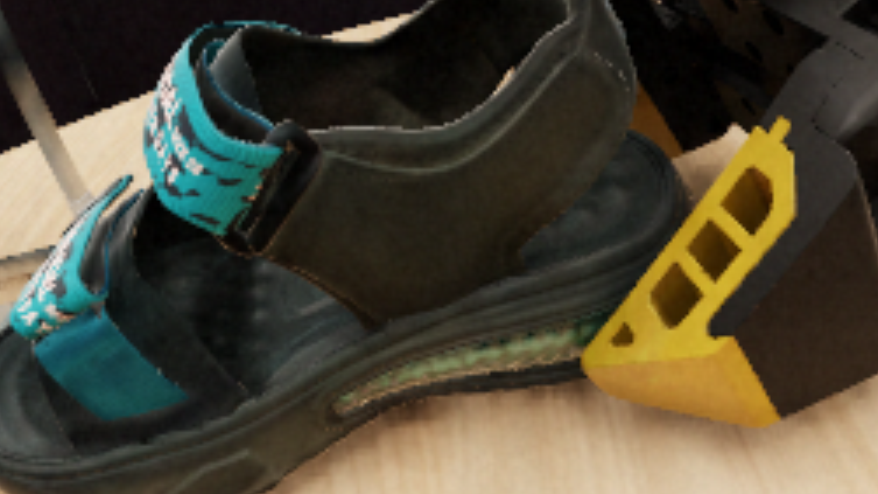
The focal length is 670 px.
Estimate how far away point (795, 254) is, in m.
0.091
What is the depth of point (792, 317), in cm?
10.0
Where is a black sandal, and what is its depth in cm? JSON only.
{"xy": [225, 289], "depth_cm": 17.2}
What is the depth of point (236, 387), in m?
0.131
